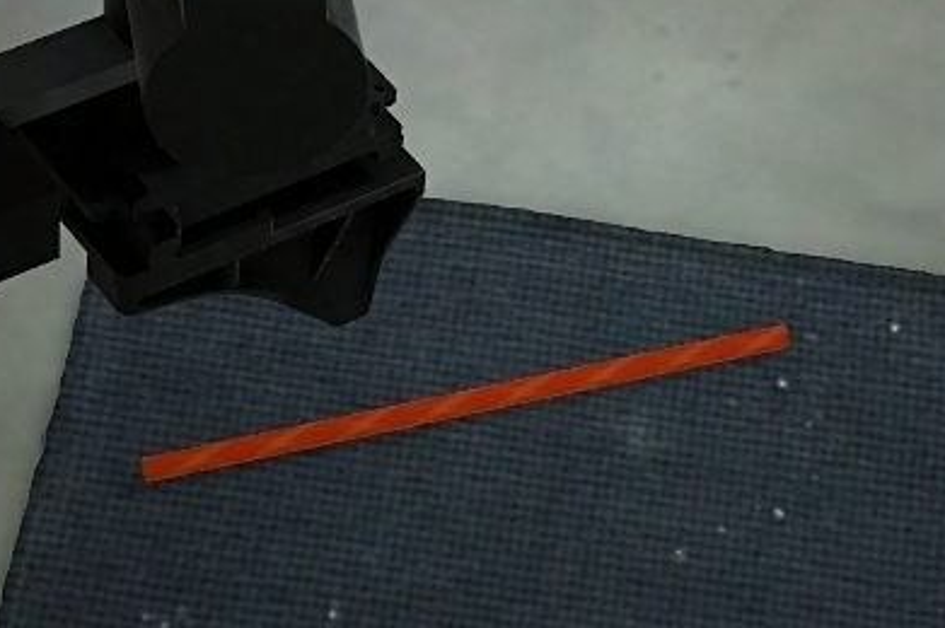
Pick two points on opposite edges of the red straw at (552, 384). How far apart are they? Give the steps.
Actual span: about 22.5 cm
Edges: (142, 470), (787, 335)
Span in pixels = sqrt((787 - 142)^2 + (470 - 335)^2) = 659 px
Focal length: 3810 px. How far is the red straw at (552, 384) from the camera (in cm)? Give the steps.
Depth = focal length * actual span / span in pixels = 3810 * 22.5 / 659 = 130.1 cm
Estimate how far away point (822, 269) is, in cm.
133.0
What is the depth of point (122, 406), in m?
1.281
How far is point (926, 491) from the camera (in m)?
1.280
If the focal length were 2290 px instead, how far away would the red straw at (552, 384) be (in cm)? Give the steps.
Depth = focal length * actual span / span in pixels = 2290 * 22.5 / 659 = 78.2 cm
